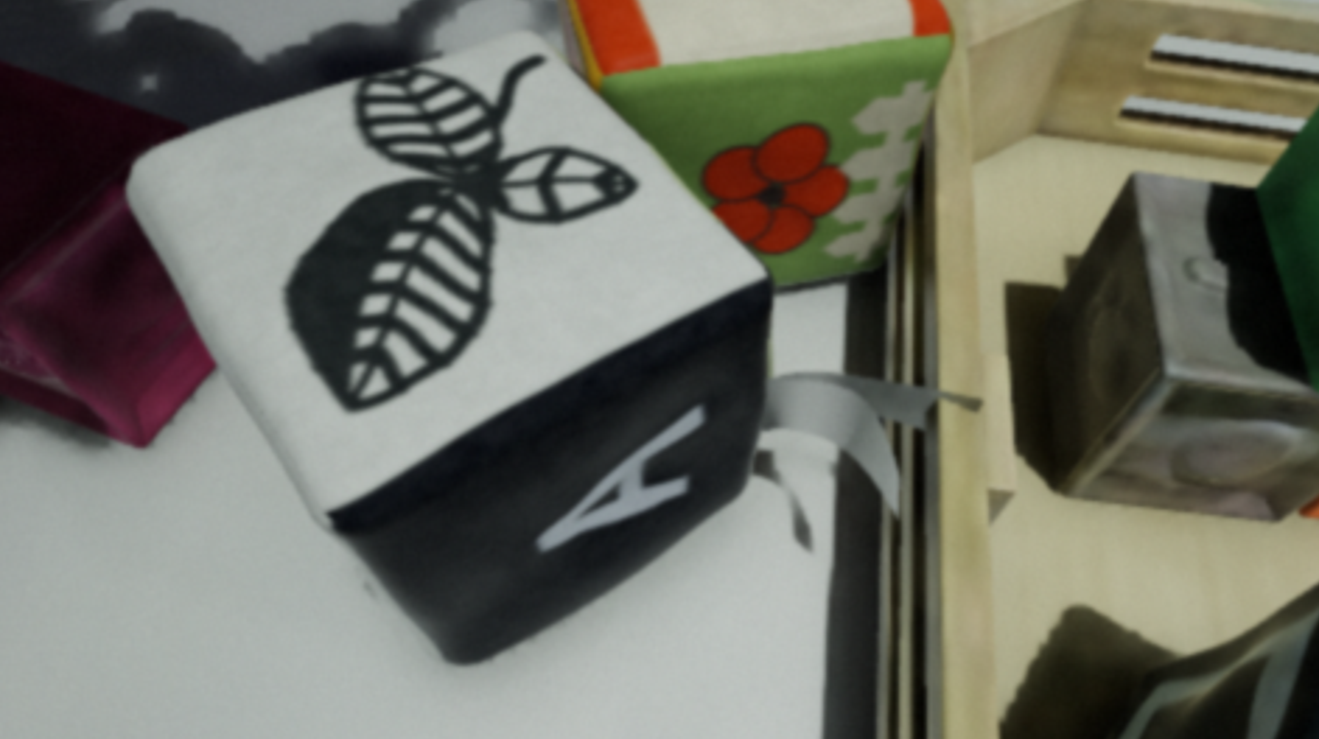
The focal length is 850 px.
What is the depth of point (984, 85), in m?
0.23
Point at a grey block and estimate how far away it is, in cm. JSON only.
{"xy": [1146, 368], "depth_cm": 17.4}
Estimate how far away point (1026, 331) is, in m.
0.23
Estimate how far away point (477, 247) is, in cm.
13.0
